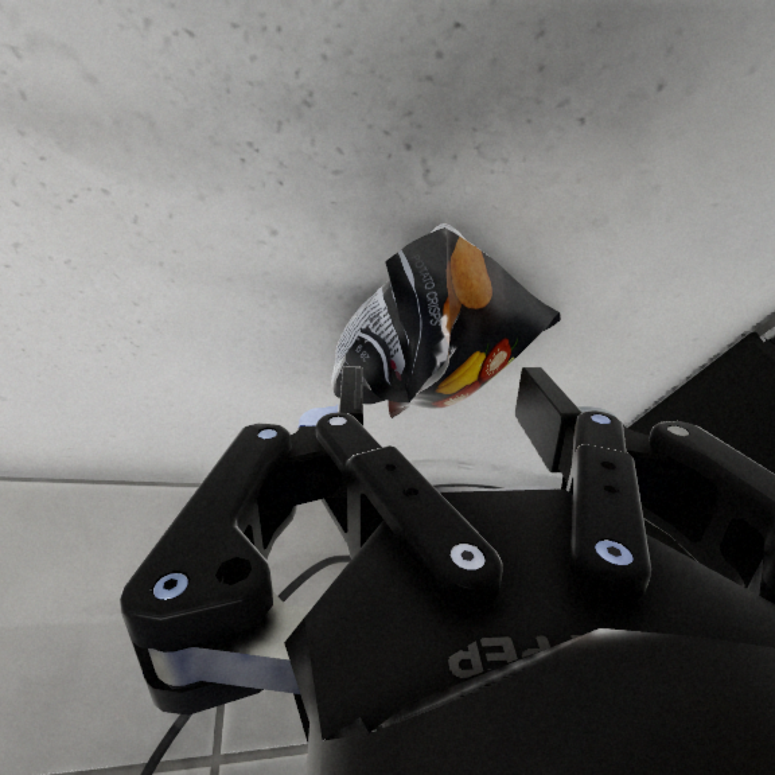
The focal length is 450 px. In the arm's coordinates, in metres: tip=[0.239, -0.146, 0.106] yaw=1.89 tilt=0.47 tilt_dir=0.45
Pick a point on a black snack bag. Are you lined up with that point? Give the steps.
Black snack bag: at (433, 320)
Spot straight below the gripper: (424, 325)
Offset right in the picture ≈ 0.004 m
Offset up in the picture ≈ 0.002 m
Picture right, in the arm's axes = (cos(yaw), sin(yaw)) = (cos(1.89), sin(1.89)) = (-0.314, 0.949)
Picture up, in the arm's axes = (-sin(yaw), cos(yaw)) = (-0.949, -0.314)
Move = offset right * picture right + offset up * picture up = 0.004 * (-0.314, 0.949) + 0.002 * (-0.949, -0.314) = (-0.003, 0.003) m
New position = tip + move = (0.239, -0.146) + (-0.003, 0.003) = (0.236, -0.143) m
Distance to move = sqrt((-0.003)^2 + 0.003^2) = 0.004 m
Lined up (within 0.02 m)? 0.004 < 0.02, so yes
